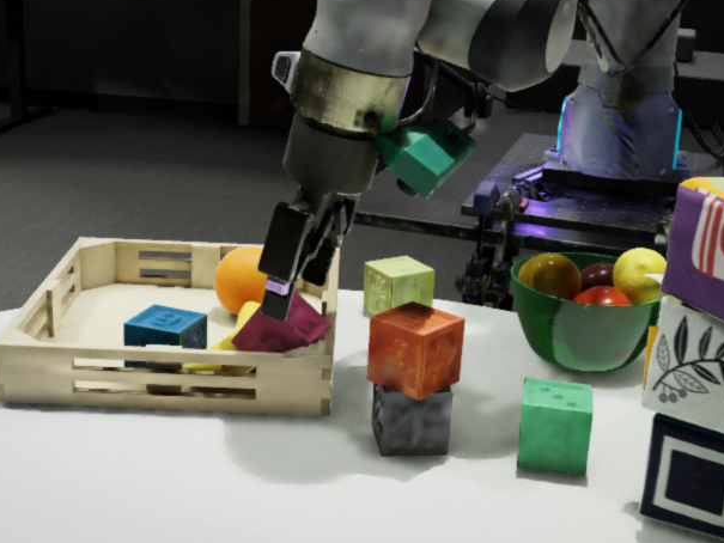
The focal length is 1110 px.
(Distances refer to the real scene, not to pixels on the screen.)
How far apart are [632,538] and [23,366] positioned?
0.501 meters

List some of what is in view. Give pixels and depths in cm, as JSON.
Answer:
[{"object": "green block", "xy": [567, 414], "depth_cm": 83.8}, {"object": "orange-red block", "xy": [415, 367], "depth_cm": 83.8}, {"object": "green bowl", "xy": [559, 342], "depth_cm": 101.0}]

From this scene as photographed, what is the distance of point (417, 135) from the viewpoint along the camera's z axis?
0.872m

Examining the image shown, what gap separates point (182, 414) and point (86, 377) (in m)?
0.085

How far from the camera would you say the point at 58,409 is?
3.016 feet

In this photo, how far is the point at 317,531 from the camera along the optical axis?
2.500 ft

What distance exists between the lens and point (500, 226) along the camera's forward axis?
1317 millimetres

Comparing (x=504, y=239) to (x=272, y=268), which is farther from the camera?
(x=504, y=239)

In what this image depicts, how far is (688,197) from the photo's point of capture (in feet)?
2.421

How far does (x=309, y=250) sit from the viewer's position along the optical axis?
2.925 ft

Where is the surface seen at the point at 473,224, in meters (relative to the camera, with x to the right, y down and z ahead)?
(0.132, -0.056, 1.320)

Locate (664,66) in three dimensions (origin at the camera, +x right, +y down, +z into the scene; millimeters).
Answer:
(370, -251, 1353)

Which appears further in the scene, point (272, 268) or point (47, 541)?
point (272, 268)

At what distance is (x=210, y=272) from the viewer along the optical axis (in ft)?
3.905

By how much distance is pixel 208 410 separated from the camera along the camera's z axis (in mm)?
930

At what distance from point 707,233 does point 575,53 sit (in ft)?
4.708

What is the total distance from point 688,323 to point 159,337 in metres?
0.441

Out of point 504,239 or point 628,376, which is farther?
point 504,239
